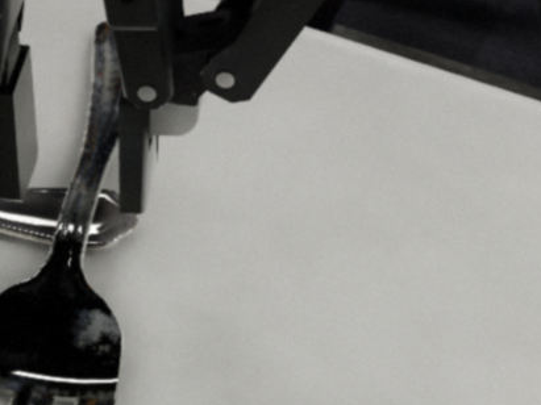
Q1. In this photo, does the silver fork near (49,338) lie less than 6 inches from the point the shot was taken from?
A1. nope

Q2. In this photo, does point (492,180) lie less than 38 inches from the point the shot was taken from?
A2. yep

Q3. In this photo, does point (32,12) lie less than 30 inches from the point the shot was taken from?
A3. yep

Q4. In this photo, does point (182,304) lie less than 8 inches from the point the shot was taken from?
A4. nope

